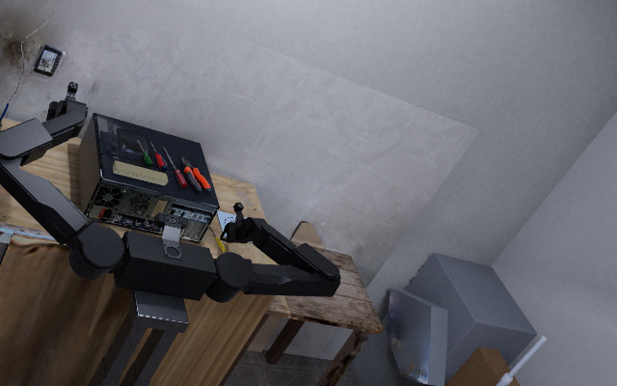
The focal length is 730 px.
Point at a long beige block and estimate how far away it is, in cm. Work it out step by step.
Location: (129, 169)
Edges: (112, 166), (167, 180)
Apparent size = √((167 - 112)² + (180 - 166)²) = 57 px
Actual size ≈ 18.5 cm
Distance = focal length · actual size / apparent size = 730 · 18.5 / 57 = 236.9 cm
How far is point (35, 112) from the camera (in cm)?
268.0
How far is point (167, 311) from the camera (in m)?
2.036
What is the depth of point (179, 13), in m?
2.606
